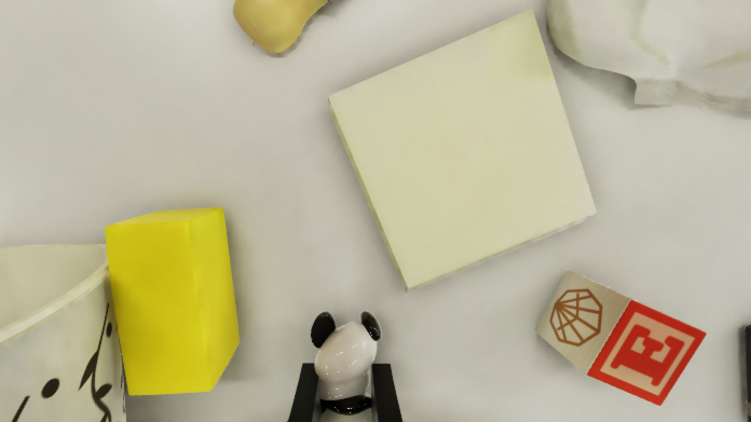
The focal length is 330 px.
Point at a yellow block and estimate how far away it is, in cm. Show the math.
Position in the image: (193, 266)
Edge pixels: (162, 210), (185, 392)
Size in pixels = sqrt((185 - 162)**2 + (392 - 210)**2) = 183 px
Real size ~ 6.3 cm
Depth = focal length * real size / size in pixels = 330 * 6.3 / 183 = 11.4 cm
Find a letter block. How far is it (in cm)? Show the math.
Position in the image: (653, 364)
Edge pixels: (598, 379), (635, 299)
Size in pixels = sqrt((635 - 598)**2 + (379 - 299)**2) = 88 px
Real size ~ 3.0 cm
Depth = focal length * real size / size in pixels = 330 * 3.0 / 88 = 11.2 cm
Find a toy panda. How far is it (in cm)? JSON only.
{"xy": [358, 341], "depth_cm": 11.6}
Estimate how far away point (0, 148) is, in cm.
13.1
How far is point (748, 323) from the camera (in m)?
0.14
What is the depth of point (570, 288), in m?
0.13
